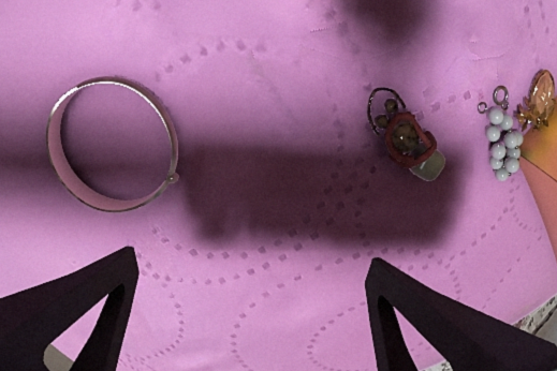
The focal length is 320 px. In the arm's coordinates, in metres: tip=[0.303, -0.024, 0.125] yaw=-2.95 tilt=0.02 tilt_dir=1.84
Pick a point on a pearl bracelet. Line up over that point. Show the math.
Pearl bracelet: pixel (513, 141)
Going straight down, the gripper lands at: (255, 206)
Error right in the picture ≈ 0.125 m
Error up in the picture ≈ 0.048 m
Picture right, in the arm's axes = (cos(yaw), sin(yaw)) = (cos(-2.95), sin(-2.95)) = (-0.982, -0.190)
Picture up, in the arm's axes = (-sin(yaw), cos(yaw)) = (0.190, -0.982)
Move = error right × picture right + error up × picture up = 0.125 × (-0.982, -0.190) + 0.048 × (0.190, -0.982) = (-0.114, -0.071) m
Target = tip + move = (0.303, -0.024) + (-0.114, -0.071) = (0.189, -0.095) m
Length of the move = √((-0.114)² + (-0.071)²) = 0.134 m
Already lined up (within 0.02 m)? 0.134 ≥ 0.02, so no
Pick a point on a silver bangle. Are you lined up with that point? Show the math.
Silver bangle: pixel (110, 205)
Going straight down, the gripper lands at: (255, 206)
Error right in the picture ≈ -0.071 m
Error up in the picture ≈ 0.000 m
Picture right, in the arm's axes = (cos(yaw), sin(yaw)) = (cos(-2.95), sin(-2.95)) = (-0.982, -0.190)
Picture up, in the arm's axes = (-sin(yaw), cos(yaw)) = (0.190, -0.982)
Move = error right × picture right + error up × picture up = -0.071 × (-0.982, -0.190) + 0.000 × (0.190, -0.982) = (0.070, 0.013) m
Target = tip + move = (0.303, -0.024) + (0.070, 0.013) = (0.373, -0.011) m
Length of the move = √(0.070² + 0.013²) = 0.071 m
Lined up (within 0.02 m)? 0.071 ≥ 0.02, so no
